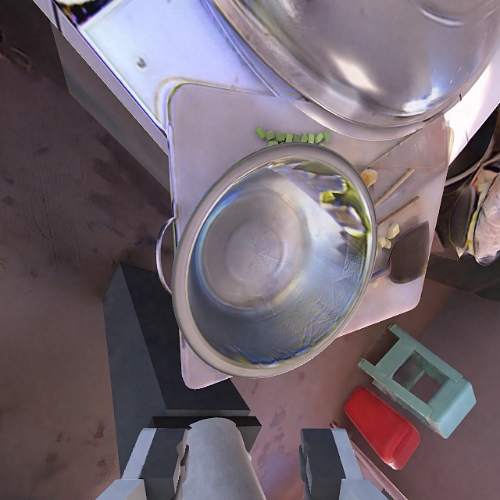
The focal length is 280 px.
How far away does the cutting board @ 219,130 sit from the point where this was shot?
[a] 14.7 cm
[b] 28.0 cm
Answer:
[b] 28.0 cm
How far is the cutting board @ 219,130 displaced sideways from the gripper fingers?
[a] left by 2.9 cm
[b] right by 2.9 cm
Answer:
[a] left by 2.9 cm
How far is the fingertip position from point 384,87?
[a] 10.5 cm
[b] 37.3 cm
[c] 70.5 cm
[d] 19.7 cm
Answer:
[b] 37.3 cm
